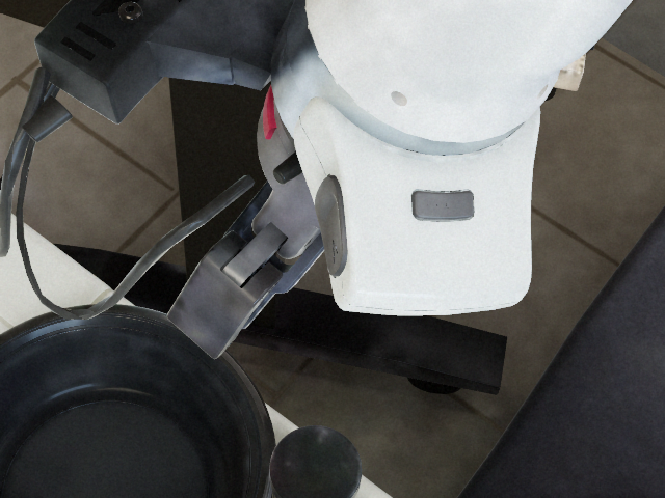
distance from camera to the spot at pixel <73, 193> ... 1.94 metres
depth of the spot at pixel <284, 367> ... 1.83 metres
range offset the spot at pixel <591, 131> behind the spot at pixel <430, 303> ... 1.60 metres
